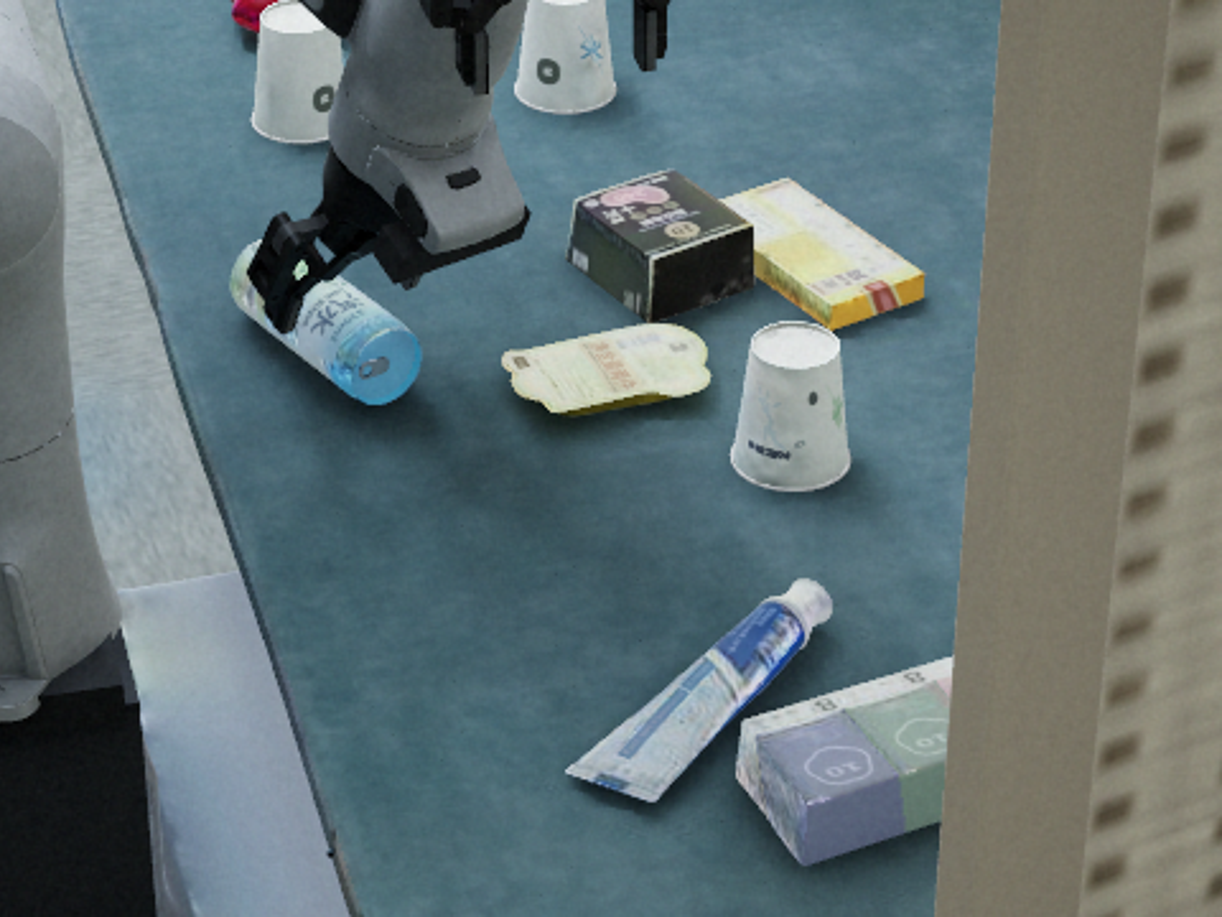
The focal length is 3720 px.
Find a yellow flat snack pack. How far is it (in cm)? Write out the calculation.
Pixel: (625, 368)
Endpoints: (517, 389), (707, 351)
Size in pixels = sqrt((707 - 517)^2 + (389 - 351)^2) = 194 px
Real size: about 12.5 cm
Distance from the camera = focal length * real size / size in pixels = 3720 * 12.5 / 194 = 239.7 cm
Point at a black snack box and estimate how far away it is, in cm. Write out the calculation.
Pixel: (665, 243)
Endpoints: (580, 271), (742, 217)
Size in pixels = sqrt((742 - 580)^2 + (271 - 217)^2) = 171 px
Real size: about 11.2 cm
Distance from the camera = focal length * real size / size in pixels = 3720 * 11.2 / 171 = 243.6 cm
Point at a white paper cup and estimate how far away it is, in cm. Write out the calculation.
Pixel: (790, 447)
Endpoints: (790, 320), (790, 491)
Size in pixels = 491 - 320 = 171 px
Real size: about 10.2 cm
Distance from the camera = focal length * real size / size in pixels = 3720 * 10.2 / 171 = 221.9 cm
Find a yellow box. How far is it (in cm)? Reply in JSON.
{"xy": [805, 255], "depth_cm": 239.7}
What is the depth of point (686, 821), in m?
1.95
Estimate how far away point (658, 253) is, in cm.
235.1
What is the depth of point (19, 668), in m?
2.02
